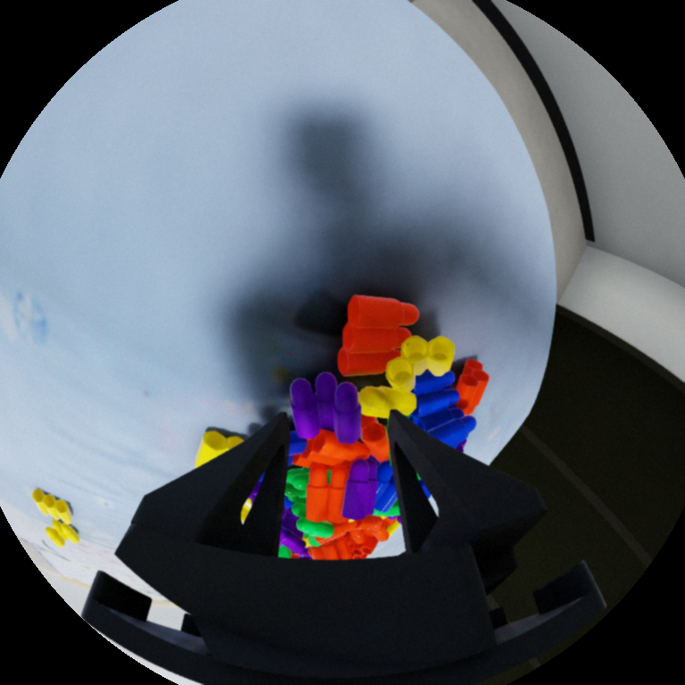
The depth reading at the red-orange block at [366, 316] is 118 mm.
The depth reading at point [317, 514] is 140 mm.
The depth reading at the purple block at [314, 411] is 138 mm.
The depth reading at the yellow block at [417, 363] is 133 mm.
